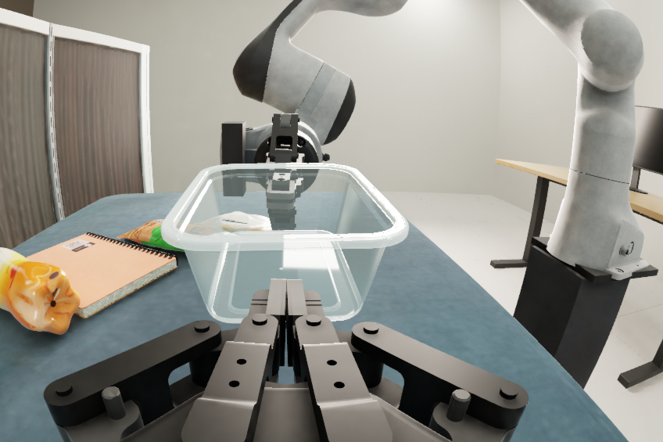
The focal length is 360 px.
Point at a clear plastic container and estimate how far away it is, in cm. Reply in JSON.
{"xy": [265, 206], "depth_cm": 27.2}
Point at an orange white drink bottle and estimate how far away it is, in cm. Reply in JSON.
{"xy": [44, 289], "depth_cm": 24.8}
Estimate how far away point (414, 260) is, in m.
0.469
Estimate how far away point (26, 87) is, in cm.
51.9
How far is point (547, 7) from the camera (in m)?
0.371
